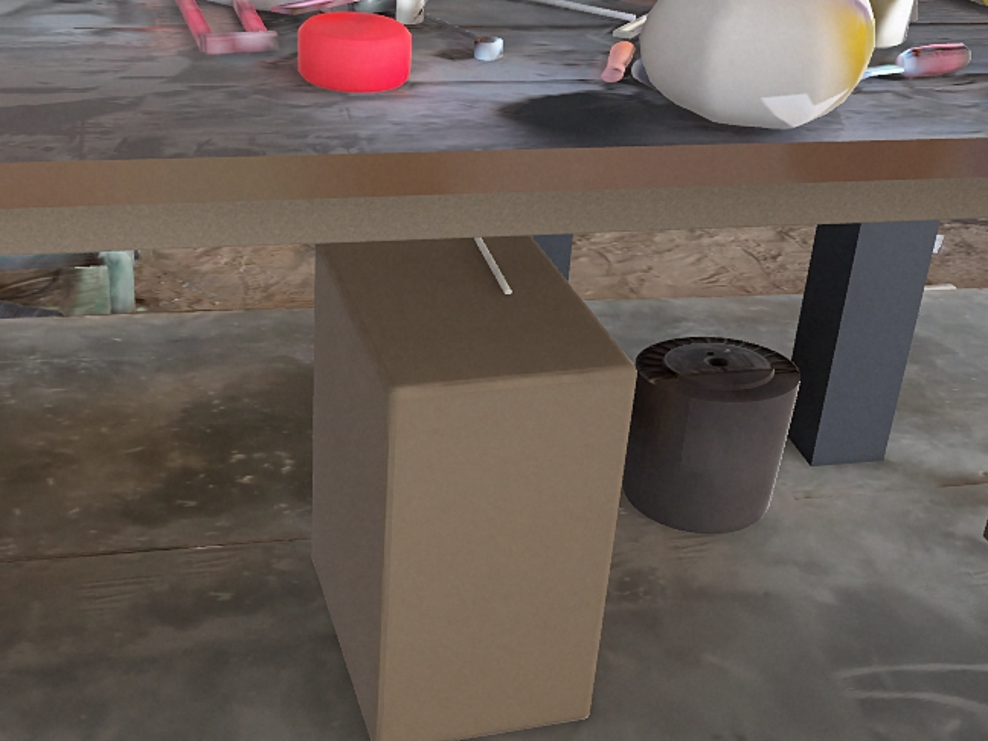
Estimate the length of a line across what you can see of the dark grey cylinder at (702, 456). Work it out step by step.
Real size ≈ 32.3 cm
Endpoints: (690, 531), (723, 338)
Size in pixels = sqrt((723 - 690)^2 + (531 - 338)^2) = 196 px
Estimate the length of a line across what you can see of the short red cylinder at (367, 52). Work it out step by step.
Real size ≈ 9.5 cm
Endpoints: (298, 52), (411, 52)
Size in pixels = 411 - 298 = 113 px
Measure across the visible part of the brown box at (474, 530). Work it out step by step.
Real size ≈ 65.2 cm
Endpoints: (474, 240), (474, 737)
Size in pixels = 737 - 240 = 497 px
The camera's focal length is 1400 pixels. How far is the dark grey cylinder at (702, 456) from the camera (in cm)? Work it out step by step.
Distance from the camera = focal length * real size / size in pixels = 1400 * 32.3 / 196 = 230.7 cm
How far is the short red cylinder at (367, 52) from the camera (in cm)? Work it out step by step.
Distance from the camera = focal length * real size / size in pixels = 1400 * 9.5 / 113 = 117.7 cm
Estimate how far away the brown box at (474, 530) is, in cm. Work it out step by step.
Distance from the camera = focal length * real size / size in pixels = 1400 * 65.2 / 497 = 183.7 cm
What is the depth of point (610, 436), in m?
1.65
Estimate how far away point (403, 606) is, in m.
1.69
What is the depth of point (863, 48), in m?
1.12
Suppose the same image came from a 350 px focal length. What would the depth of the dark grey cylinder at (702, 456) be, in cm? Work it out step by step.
Distance from the camera = focal length * real size / size in pixels = 350 * 32.3 / 196 = 57.7 cm
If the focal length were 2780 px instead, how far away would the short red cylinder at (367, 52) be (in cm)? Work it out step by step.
Distance from the camera = focal length * real size / size in pixels = 2780 * 9.5 / 113 = 233.7 cm
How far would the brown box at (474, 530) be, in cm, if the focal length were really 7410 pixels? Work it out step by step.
Distance from the camera = focal length * real size / size in pixels = 7410 * 65.2 / 497 = 972.1 cm
